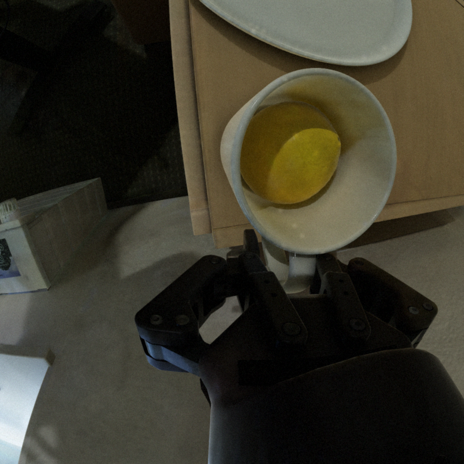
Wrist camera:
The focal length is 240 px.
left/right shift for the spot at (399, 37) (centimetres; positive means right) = 14.5
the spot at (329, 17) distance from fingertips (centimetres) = 21.1
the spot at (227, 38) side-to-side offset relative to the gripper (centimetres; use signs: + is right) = -3.5
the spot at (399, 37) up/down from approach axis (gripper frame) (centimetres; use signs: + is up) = 20.4
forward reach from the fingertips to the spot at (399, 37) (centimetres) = 5.9
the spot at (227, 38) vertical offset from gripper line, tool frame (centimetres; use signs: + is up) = 15.9
